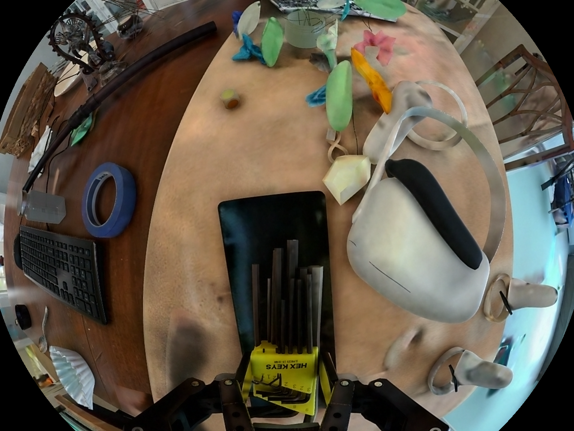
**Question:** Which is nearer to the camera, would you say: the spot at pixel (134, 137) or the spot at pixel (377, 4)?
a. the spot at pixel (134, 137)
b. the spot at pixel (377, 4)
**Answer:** b.

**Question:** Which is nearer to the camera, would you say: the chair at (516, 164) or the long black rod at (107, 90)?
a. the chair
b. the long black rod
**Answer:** b.

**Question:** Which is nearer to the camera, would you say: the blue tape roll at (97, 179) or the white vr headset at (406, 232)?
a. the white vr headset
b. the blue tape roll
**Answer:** a.

